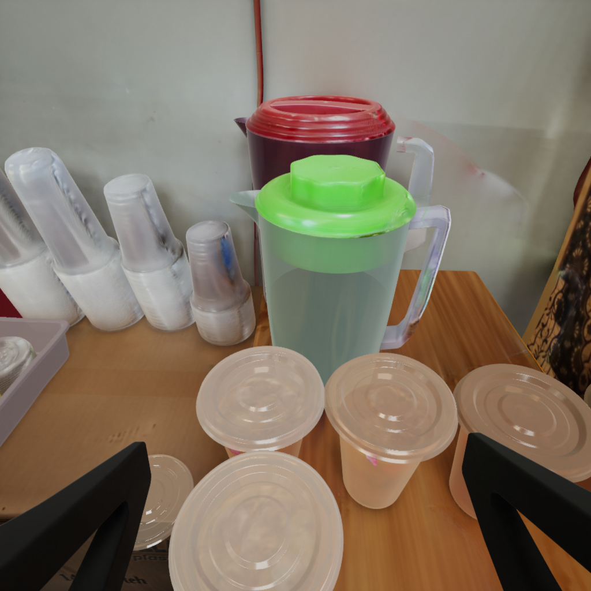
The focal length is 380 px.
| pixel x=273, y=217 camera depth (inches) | 11.6 |
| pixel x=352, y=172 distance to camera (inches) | 11.9 |
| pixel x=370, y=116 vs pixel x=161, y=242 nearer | pixel x=370, y=116 |
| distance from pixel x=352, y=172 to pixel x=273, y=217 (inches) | 2.9 |
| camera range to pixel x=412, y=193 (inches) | 17.3 |
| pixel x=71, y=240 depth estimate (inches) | 19.1 |
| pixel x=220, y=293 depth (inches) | 20.7 |
